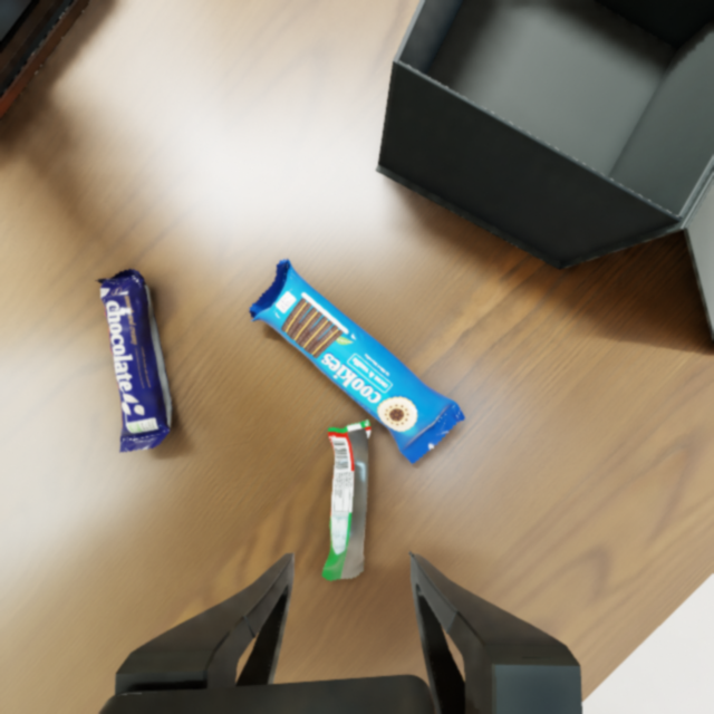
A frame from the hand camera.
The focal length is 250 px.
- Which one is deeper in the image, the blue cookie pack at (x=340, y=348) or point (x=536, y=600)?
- Probably point (x=536, y=600).
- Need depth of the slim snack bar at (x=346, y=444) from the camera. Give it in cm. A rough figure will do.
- It's about 20 cm away.
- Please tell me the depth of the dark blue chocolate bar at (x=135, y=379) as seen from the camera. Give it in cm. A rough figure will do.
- Roughly 20 cm.
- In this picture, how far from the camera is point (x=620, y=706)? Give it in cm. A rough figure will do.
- 26 cm.
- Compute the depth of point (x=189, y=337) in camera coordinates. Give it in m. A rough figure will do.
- Roughly 0.22 m from the viewpoint.
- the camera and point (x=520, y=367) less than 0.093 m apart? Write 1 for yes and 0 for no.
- 0
